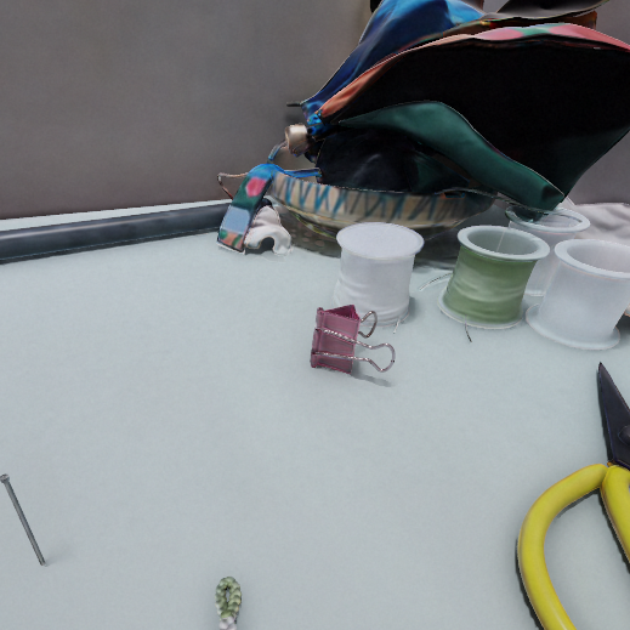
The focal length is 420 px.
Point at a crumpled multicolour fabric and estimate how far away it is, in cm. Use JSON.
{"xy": [441, 85], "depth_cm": 25.3}
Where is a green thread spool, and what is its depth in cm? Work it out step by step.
Pixel: (493, 300)
Opposite edges: (454, 268), (522, 297)
Size in the image = √((522 − 454)² + (297 − 268)²) = 74 px
Physical size ≈ 4.2 cm
Distance from the camera = focal length × physical size ÷ size in the image = 420 × 4.2 ÷ 74 = 23.8 cm
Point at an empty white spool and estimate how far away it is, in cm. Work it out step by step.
Pixel: (595, 277)
Opposite edges: (569, 347), (616, 242)
Size in the image = √((616 − 569)² + (347 − 242)²) = 115 px
Physical size ≈ 6.4 cm
Distance from the camera = focal length × physical size ÷ size in the image = 420 × 6.4 ÷ 115 = 23.4 cm
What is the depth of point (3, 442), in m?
0.180
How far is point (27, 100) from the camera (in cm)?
34.1
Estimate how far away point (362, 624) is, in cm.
12.6
